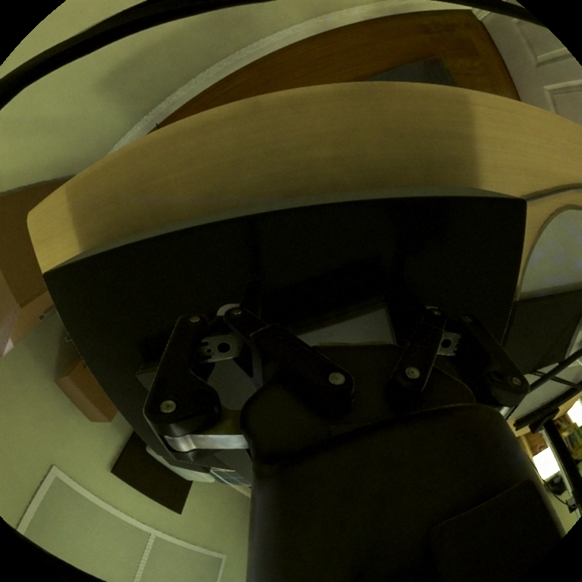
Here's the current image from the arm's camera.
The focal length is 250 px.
- Is pixel 391,414 nearer than 10 centimetres to the camera or not? Return a boolean.
- True
- Is pixel 458,216 nearer than 30 centimetres to the camera or not? Return a boolean.
- True
- Is pixel 303,302 nearer than 30 centimetres to the camera or not? Return a boolean.
- True
- Is pixel 130,329 nearer than 10 centimetres to the camera or not? Return a boolean.
- False
- Is pixel 280,414 nearer than 4 centimetres to the camera or not? Return a boolean.
- False
- Is pixel 4,273 nearer than 30 centimetres to the camera or not? Return a boolean.
- False
- Estimate how far pixel 4,273 lies from pixel 130,329 in the physical scene. A rough figure will do. Spell it out.
- Eighty-seven centimetres.
- What distance separates pixel 391,414 from pixel 280,414? A rough figure will do. Spell it out.
- Three centimetres.
